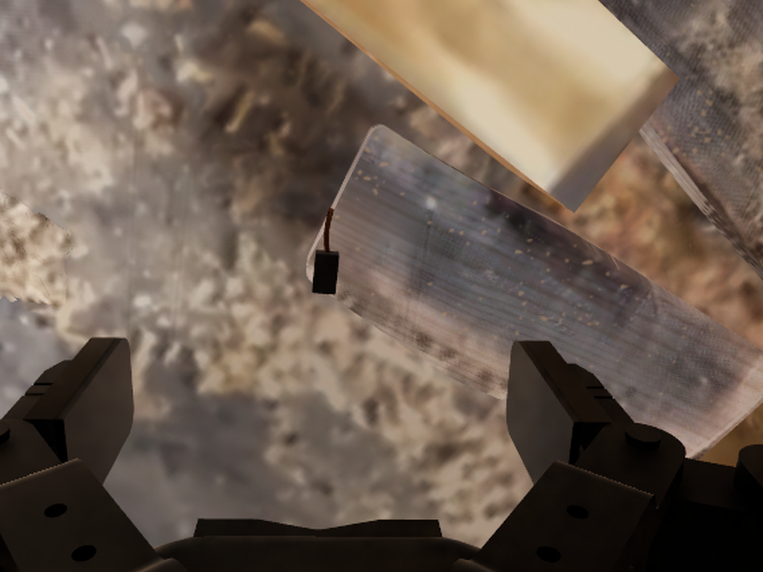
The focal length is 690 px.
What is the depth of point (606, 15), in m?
0.16
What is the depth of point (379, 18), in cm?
15.7
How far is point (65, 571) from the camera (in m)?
0.07
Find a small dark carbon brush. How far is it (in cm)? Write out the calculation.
Position in the image: (328, 283)
Edge pixels: (323, 293), (331, 208)
Size in the image = sqrt((331 - 323)^2 + (293 - 208)^2) = 85 px
Physical size ≈ 2.9 cm
Depth = focal length * physical size / size in the image = 690 * 2.9 / 85 = 23.5 cm
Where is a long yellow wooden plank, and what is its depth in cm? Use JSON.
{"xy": [555, 55], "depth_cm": 16.0}
